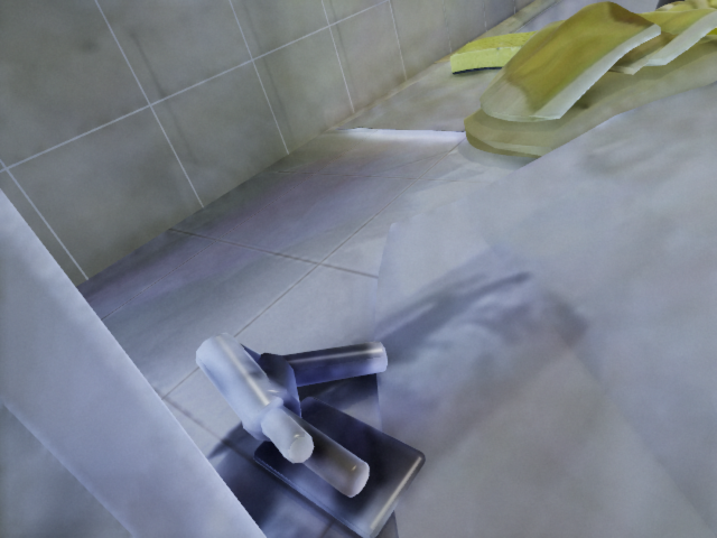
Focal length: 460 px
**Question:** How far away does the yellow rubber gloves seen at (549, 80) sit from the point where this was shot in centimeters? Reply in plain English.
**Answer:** 31.0 centimeters or so.

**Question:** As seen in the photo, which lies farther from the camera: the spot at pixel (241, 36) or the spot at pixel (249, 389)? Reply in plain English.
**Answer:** the spot at pixel (241, 36)

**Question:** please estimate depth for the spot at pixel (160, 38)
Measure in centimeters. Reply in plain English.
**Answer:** It's roughly 36.1 centimeters from the lens.

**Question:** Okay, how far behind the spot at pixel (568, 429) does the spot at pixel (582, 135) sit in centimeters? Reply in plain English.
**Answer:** Close to 13.6 centimeters.

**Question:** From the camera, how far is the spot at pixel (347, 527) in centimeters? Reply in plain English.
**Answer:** That's 13.9 centimeters.

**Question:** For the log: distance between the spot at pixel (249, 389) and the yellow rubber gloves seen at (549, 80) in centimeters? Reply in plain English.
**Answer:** They're about 28.6 centimeters apart.

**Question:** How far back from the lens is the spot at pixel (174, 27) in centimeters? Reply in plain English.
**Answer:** Maybe 36.8 centimeters.

